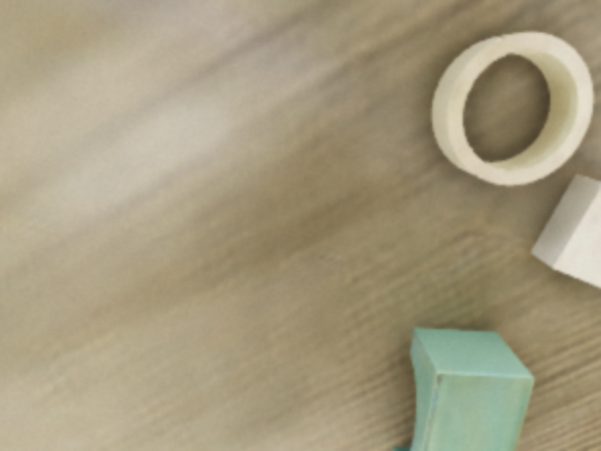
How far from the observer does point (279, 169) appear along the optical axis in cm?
15.3

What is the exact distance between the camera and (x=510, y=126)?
15.2cm

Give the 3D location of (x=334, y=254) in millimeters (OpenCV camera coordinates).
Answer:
(11, 10, 162)

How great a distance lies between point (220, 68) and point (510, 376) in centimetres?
12.3

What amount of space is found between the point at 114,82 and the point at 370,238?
90 mm

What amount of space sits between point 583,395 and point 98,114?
19.2 centimetres

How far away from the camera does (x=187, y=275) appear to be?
0.162 m

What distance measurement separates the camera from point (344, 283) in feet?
0.540

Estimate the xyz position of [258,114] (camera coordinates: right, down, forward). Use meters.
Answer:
(-0.012, -0.032, 0.148)

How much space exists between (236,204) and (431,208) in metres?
0.062

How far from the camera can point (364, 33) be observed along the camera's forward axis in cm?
14.3

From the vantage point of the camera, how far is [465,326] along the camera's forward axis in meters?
0.171

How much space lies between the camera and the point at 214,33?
0.465 ft

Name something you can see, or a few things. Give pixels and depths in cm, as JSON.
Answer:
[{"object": "wooden ring", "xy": [447, 124], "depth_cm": 13.6}, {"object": "small square block", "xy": [575, 236], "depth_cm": 14.7}]

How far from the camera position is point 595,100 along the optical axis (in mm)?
151
